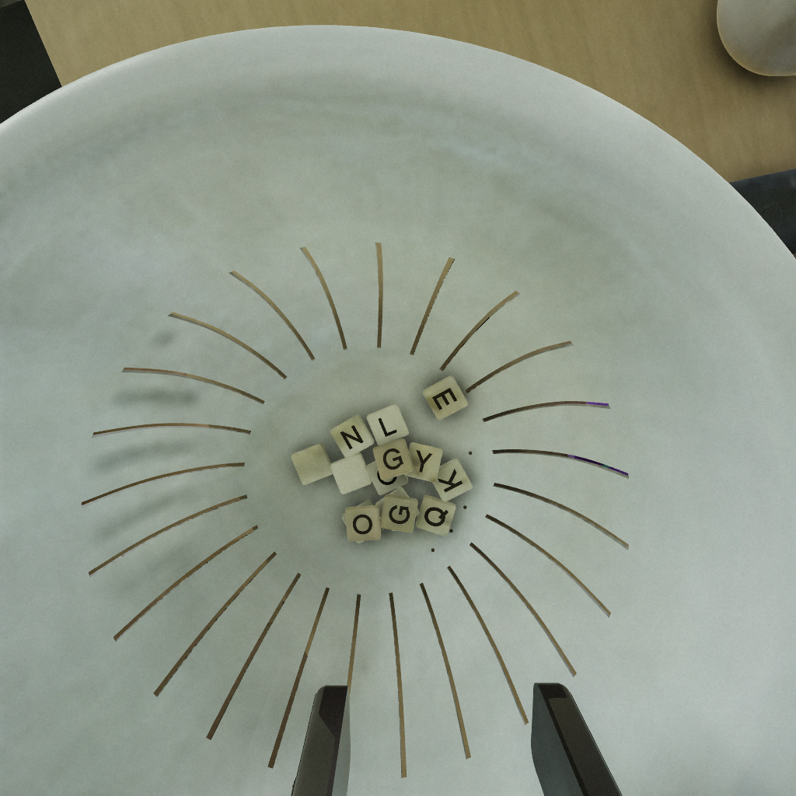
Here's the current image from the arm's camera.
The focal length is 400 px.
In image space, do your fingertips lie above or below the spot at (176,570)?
Below

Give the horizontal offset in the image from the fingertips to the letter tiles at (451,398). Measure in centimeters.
Right by 2 cm

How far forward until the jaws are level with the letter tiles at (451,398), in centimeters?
13 cm

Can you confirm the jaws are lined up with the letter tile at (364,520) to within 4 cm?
Yes

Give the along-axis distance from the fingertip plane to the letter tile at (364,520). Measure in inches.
5 in

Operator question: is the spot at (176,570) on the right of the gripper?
No

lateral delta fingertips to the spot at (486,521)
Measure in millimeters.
Right by 39 mm

